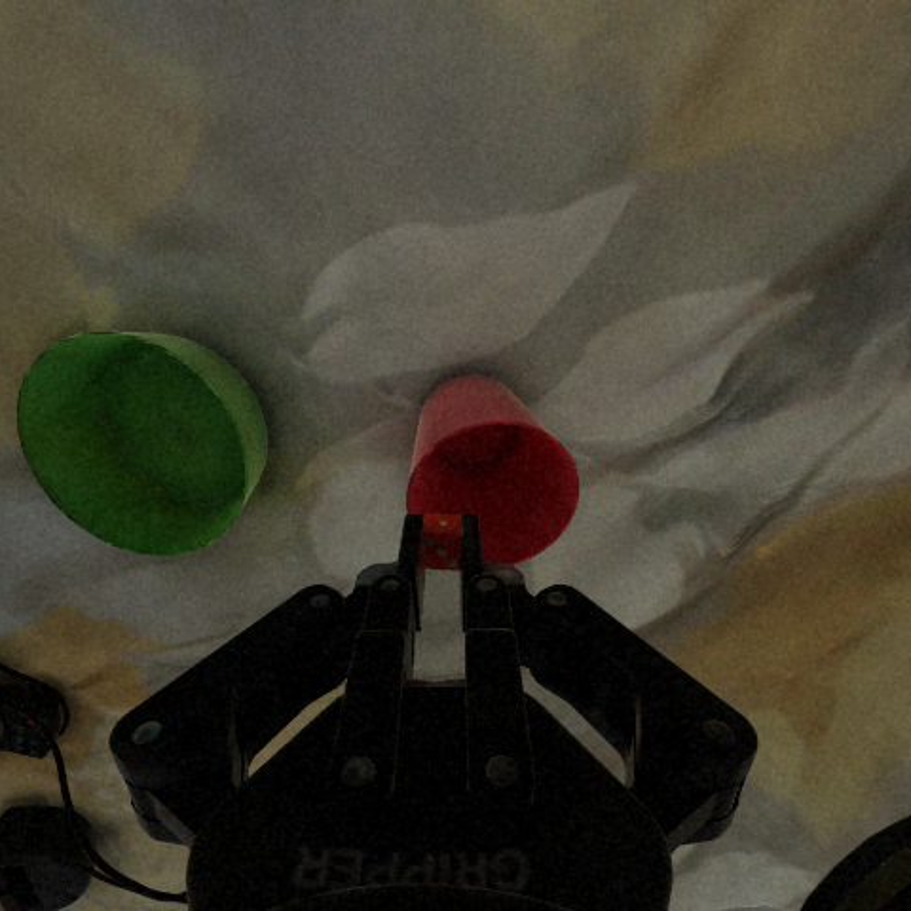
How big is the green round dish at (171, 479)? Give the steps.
True size ≈ 12.4 cm
Opposite edges: (20, 444), (267, 444)
Size in pixels = 267 - 20 = 247 px
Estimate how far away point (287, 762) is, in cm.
10.4
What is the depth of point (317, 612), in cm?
13.9
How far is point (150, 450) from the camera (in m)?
0.32
